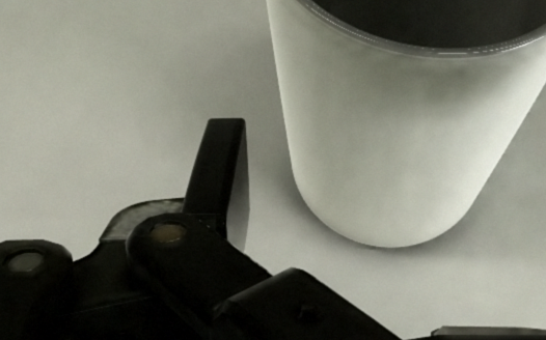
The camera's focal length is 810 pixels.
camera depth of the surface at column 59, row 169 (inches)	12
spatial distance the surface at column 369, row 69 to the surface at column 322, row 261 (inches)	5
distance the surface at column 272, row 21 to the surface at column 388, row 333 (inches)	5
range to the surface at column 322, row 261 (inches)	11
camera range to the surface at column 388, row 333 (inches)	3
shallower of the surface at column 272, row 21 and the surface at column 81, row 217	surface at column 272, row 21
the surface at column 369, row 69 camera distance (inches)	7
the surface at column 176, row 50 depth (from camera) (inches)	13
